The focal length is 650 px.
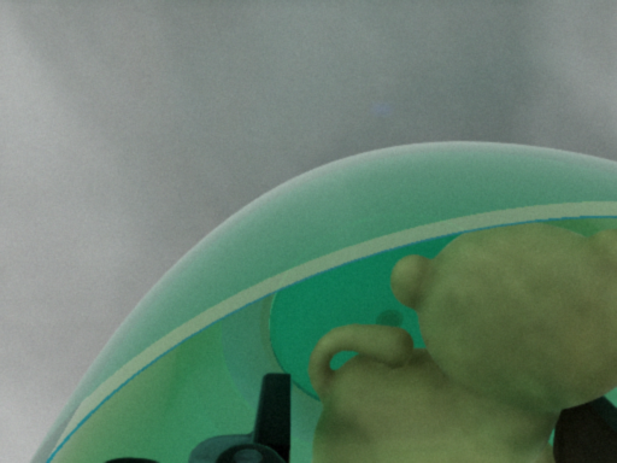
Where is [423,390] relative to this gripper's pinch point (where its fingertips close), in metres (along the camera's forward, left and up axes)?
(-0.013, 0.001, 0.006)

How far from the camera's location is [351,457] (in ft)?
0.518

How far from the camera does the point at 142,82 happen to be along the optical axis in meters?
0.139

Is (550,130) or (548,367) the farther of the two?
(550,130)

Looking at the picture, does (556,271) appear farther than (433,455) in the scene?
No

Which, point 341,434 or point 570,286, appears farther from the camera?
point 341,434

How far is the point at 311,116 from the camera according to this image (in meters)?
0.146

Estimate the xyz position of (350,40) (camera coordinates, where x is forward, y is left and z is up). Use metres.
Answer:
(0.139, -0.009, 0.041)

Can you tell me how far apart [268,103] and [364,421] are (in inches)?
3.03

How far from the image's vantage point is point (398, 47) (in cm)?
14.0

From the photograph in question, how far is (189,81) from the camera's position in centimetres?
14.0

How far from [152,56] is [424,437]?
0.105 metres

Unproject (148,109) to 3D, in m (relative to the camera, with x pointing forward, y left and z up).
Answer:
(0.142, 0.035, 0.027)

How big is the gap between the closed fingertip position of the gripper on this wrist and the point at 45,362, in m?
0.098

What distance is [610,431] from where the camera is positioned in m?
0.133

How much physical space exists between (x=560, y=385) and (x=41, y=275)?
0.399ft

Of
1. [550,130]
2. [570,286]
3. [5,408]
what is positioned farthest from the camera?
[5,408]

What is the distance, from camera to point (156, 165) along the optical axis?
14.9cm

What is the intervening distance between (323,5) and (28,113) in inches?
2.65

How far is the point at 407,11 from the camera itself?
5.39 inches

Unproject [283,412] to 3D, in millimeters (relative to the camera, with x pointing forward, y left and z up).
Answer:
(135, 5, -38)

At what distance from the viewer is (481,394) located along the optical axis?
0.143 metres

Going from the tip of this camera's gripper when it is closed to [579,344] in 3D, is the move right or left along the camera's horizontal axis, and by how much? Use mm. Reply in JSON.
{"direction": "right", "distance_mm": 25}

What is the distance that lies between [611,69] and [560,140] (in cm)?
1.9

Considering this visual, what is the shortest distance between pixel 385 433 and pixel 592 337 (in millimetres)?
53

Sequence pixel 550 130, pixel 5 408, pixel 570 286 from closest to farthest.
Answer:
pixel 570 286 → pixel 550 130 → pixel 5 408
